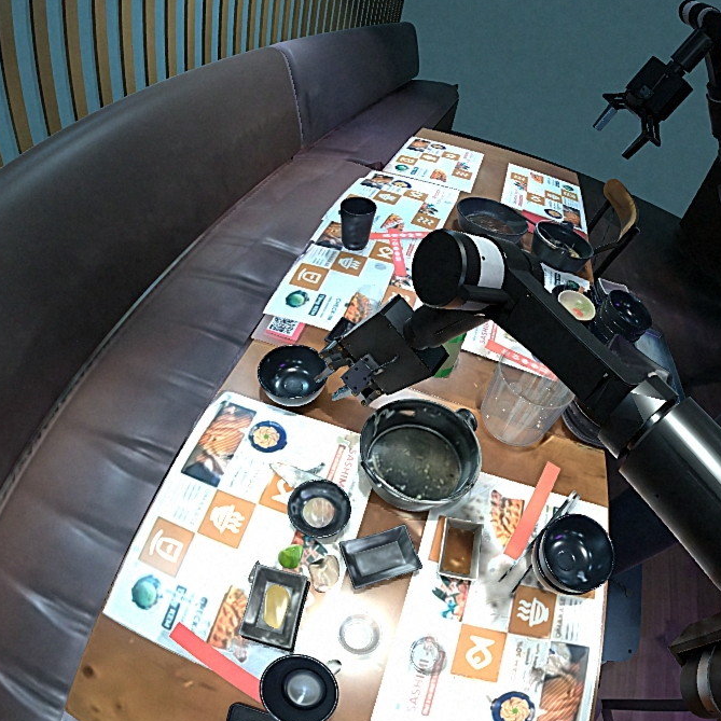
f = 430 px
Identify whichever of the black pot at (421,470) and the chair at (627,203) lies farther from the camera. chair
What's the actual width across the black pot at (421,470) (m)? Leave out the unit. 0.17
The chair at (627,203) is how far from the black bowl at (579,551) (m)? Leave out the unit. 1.28
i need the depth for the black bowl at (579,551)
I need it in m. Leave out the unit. 0.58
